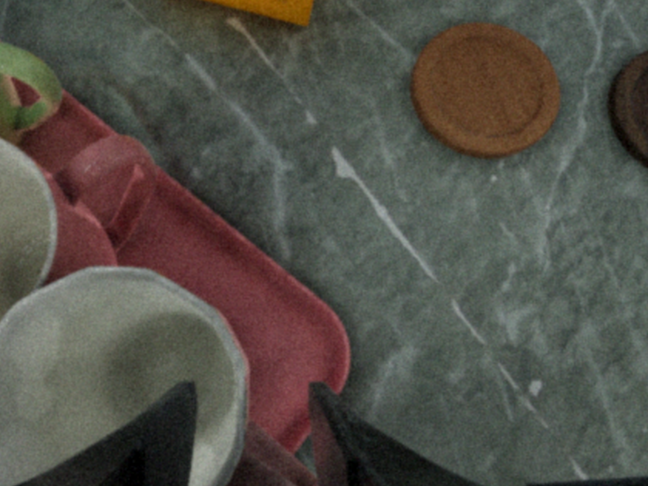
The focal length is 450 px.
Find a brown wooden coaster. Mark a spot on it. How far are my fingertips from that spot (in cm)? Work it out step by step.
Where the fingertips would meet: pixel (251, 377), depth ≈ 13.7 cm
Brown wooden coaster: pixel (474, 104), depth ≈ 27.7 cm
Ahead = object depth - fingertip depth = 27.7 - 13.7 = 14.0 cm
Right of the fingertips ≈ 13.2 cm
Down from the fingertips ≈ -12.7 cm
Distance = √(ahead² + right² + down²) = √(14.0² + 13.2² + (-12.7)²) = 23.1 cm
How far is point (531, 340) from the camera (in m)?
0.25
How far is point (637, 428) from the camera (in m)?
0.24
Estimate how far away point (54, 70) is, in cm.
28.6
